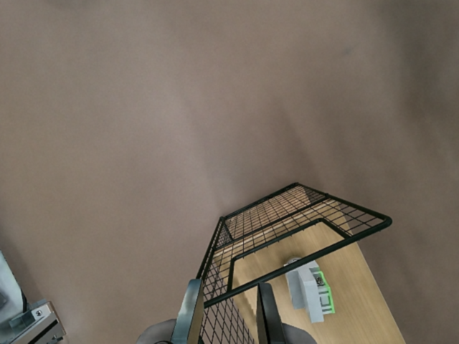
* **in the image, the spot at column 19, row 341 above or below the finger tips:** below
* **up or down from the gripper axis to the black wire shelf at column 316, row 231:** down
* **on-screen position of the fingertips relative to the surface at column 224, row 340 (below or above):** above
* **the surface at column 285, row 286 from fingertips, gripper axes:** 2.6 inches to the right, 3.0 inches down, 4.5 inches forward
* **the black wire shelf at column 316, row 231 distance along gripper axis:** 4.6 inches
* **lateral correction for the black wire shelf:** right
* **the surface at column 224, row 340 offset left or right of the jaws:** 0.3 inches to the left
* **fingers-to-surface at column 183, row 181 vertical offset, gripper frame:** 0.6 inches up
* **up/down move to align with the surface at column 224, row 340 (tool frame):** 11.7 inches down
